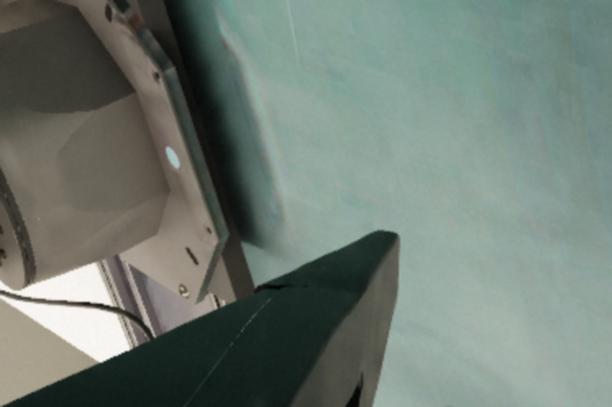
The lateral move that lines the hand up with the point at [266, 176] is 4.2 inches to the left.
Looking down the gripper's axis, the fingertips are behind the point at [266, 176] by 13.1 inches.
